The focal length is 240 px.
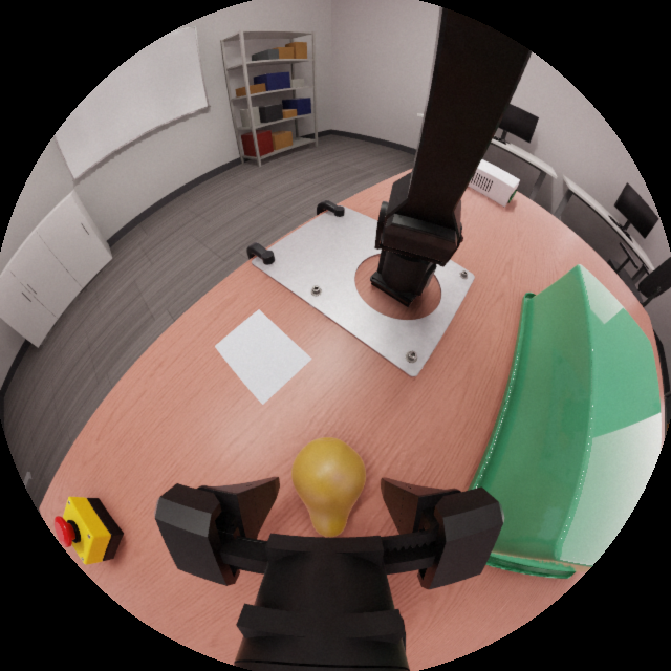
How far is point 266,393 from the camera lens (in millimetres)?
247

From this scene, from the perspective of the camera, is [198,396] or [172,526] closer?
[172,526]

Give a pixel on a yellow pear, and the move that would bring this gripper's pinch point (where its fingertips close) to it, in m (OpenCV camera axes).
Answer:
(324, 482), offset (-0.003, -0.014, -0.019)

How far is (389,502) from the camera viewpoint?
141mm

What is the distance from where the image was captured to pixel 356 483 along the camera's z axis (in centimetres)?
15.7

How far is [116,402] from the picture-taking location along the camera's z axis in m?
0.23

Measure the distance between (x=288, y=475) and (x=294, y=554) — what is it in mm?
151

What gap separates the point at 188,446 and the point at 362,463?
19.3 centimetres

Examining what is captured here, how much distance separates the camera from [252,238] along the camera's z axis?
1.51 meters

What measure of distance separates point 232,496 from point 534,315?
415mm

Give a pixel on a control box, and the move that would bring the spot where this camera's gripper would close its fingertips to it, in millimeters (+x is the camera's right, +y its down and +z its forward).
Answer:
(494, 185), offset (443, -536, 292)

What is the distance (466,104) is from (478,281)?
32.3 centimetres

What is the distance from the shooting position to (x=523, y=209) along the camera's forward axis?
513mm

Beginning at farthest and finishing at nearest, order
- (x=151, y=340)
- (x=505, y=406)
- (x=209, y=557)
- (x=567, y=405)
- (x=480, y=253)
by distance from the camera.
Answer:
(x=151, y=340), (x=480, y=253), (x=505, y=406), (x=567, y=405), (x=209, y=557)

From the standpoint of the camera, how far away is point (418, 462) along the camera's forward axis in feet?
0.69

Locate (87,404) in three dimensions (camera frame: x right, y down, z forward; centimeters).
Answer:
(-158.0, 43.8, 87.6)

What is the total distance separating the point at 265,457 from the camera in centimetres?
21.3

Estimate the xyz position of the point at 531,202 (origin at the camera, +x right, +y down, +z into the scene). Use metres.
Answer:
(0.707, -0.479, 0.558)

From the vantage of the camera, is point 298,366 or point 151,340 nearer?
point 298,366
